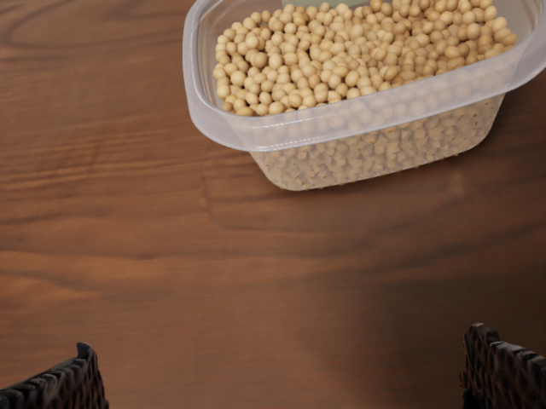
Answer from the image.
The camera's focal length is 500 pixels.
1. Identify the one closer to the camera: the spot at x=4, y=119 or the spot at x=212, y=360.
spot at x=212, y=360
2. How far away does the spot at x=320, y=369 sit from the point where this was shot in mm?
214
3. How far back from the lens is the spot at x=321, y=341 in mm?
221
